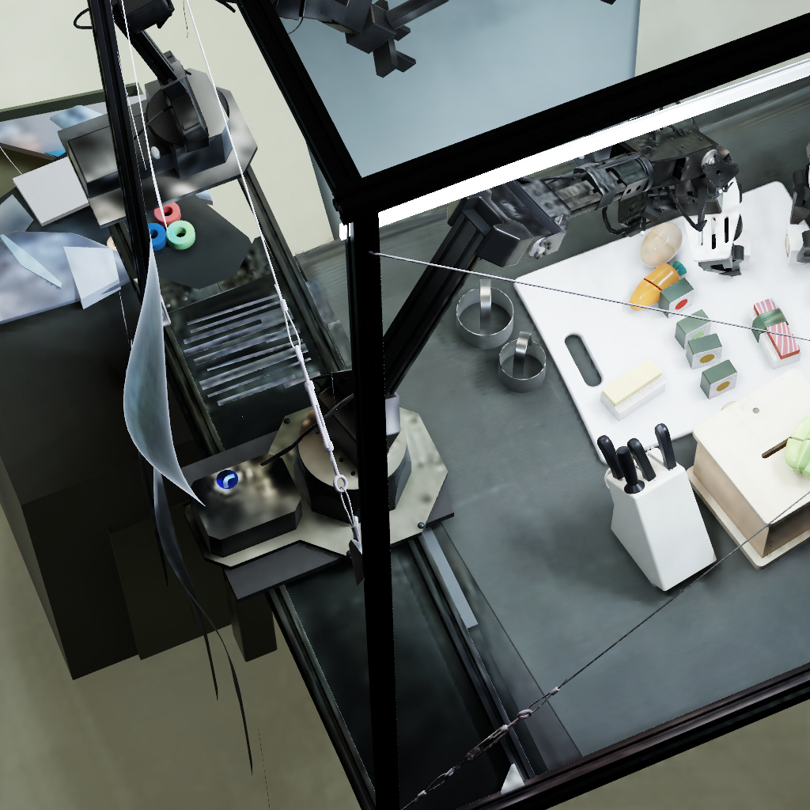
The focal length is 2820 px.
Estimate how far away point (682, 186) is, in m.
3.301
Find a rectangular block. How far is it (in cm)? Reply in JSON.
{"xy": [631, 406], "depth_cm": 331.6}
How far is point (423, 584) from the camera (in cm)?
323.8
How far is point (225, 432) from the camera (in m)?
3.341
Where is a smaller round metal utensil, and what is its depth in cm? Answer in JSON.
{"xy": [519, 380], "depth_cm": 333.3}
